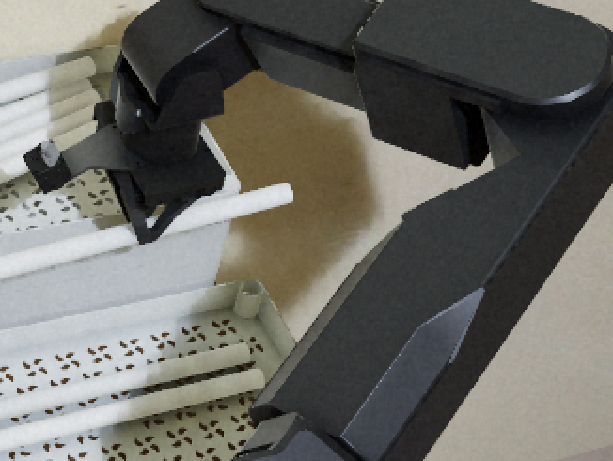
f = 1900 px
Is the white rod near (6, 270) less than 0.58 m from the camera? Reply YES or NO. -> NO
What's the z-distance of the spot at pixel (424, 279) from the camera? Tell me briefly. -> Somewhere near 1.13 m.
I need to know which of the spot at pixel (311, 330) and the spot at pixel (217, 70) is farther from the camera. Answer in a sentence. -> The spot at pixel (217, 70) sits farther back.
